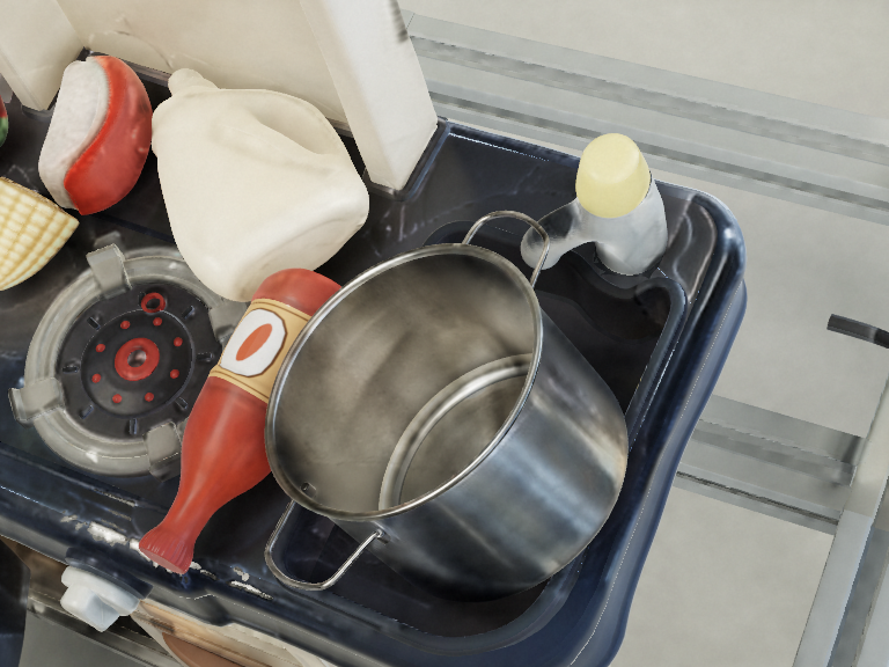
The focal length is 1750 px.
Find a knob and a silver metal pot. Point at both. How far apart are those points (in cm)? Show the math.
Knob: at (92, 591), depth ≈ 57.5 cm
Silver metal pot: at (474, 417), depth ≈ 58.8 cm
Gap in the image plane ≈ 13.7 cm
Depth gap = 58.8 - 57.5 = 1.3 cm
Distance = √(gap in the image plane² + depth gap²) = √(13.7² + 1.3²) = 13.8 cm
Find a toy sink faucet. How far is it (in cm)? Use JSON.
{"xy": [636, 243], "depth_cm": 56.7}
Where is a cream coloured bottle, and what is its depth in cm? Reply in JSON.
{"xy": [276, 211], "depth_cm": 56.9}
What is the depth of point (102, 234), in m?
0.63
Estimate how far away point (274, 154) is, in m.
0.58
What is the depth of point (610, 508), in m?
0.54
